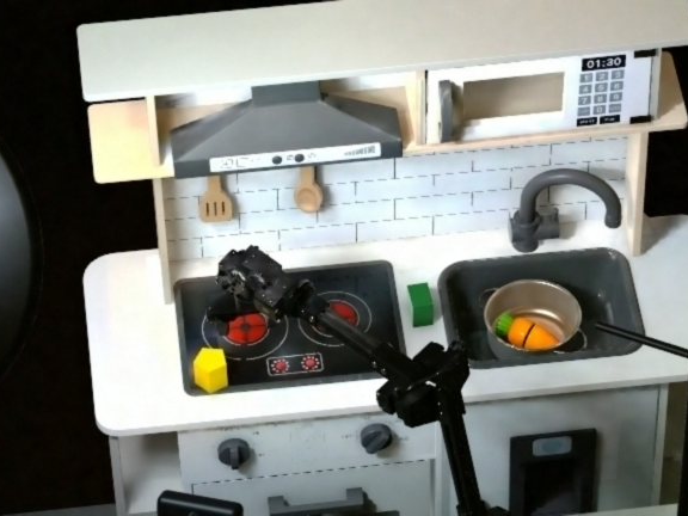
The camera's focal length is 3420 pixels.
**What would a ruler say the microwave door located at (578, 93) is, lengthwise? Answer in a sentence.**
I'd say 0.27 m.

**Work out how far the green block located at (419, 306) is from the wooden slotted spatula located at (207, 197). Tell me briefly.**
About 0.29 m, straight-line.

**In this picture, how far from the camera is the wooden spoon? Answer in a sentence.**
It's roughly 4.23 m from the lens.

